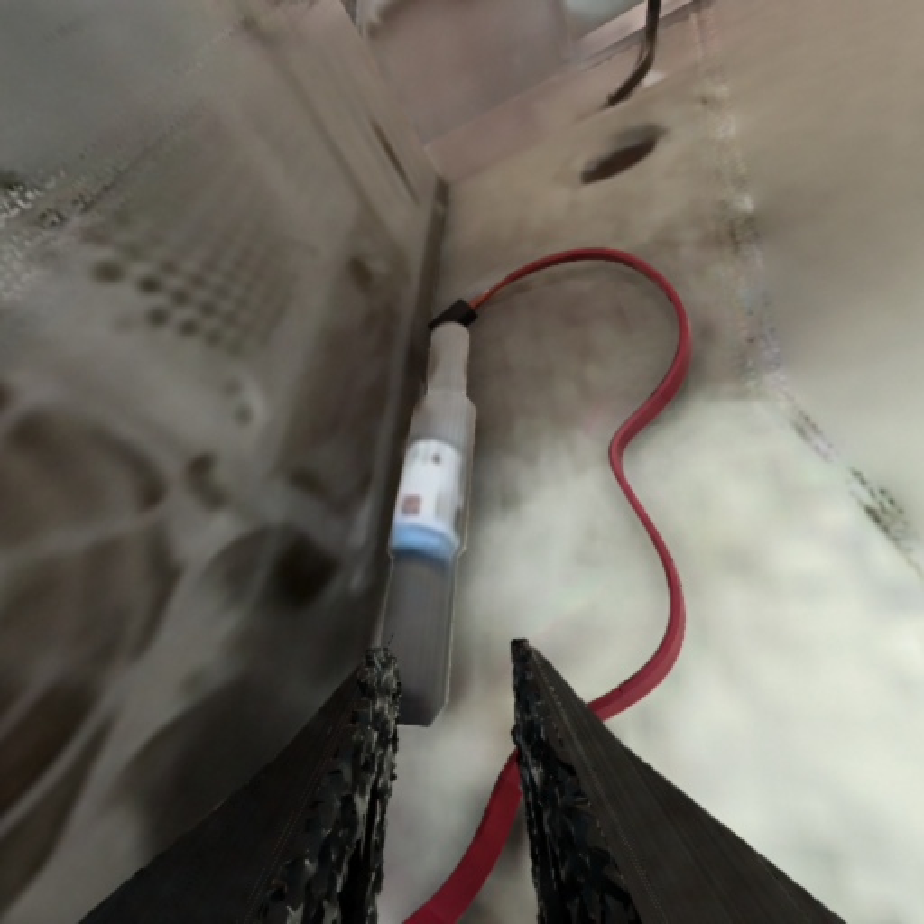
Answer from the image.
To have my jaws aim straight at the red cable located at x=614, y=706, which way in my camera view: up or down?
Down
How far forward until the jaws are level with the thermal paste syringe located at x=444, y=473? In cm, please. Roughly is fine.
7cm
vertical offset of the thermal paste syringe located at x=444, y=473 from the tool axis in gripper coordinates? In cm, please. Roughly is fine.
Up by 1cm
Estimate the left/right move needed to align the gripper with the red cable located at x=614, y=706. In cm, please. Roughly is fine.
Right by 4cm
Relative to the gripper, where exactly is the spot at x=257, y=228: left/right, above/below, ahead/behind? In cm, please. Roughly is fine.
Left by 6cm, then up by 8cm, then forward by 10cm
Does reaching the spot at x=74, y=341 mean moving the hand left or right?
Left
